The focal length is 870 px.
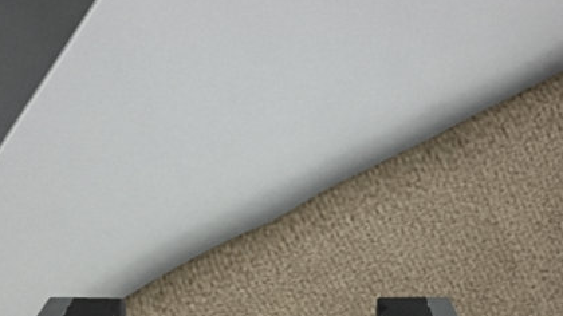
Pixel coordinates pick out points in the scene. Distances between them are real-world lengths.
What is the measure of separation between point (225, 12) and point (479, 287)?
15.7cm

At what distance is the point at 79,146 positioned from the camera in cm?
35.5

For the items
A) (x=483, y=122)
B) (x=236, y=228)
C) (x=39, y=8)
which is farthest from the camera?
(x=39, y=8)

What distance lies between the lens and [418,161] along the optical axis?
346 millimetres

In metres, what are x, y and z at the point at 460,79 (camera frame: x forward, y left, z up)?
(0.352, -0.073, 0.032)

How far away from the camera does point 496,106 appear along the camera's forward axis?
1.137 feet

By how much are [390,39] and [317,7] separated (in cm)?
3.3

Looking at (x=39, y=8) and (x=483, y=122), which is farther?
(x=39, y=8)

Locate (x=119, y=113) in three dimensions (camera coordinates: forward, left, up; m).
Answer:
(0.352, 0.066, 0.018)

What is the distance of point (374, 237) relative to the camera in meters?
0.355

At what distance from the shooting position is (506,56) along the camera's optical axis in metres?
0.350

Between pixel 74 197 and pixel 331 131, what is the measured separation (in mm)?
110

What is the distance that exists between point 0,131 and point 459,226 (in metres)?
0.945

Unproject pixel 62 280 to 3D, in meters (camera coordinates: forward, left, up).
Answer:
(0.372, 0.094, -0.052)

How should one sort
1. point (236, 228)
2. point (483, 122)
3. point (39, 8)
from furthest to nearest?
point (39, 8) > point (236, 228) > point (483, 122)

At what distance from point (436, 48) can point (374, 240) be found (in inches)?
3.23

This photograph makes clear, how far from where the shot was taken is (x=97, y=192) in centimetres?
36.1

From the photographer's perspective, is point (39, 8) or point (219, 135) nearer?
point (219, 135)

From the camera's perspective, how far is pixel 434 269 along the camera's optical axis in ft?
1.196

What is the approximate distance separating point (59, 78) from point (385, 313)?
221 millimetres

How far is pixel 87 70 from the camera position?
1.136 ft

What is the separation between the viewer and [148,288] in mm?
362
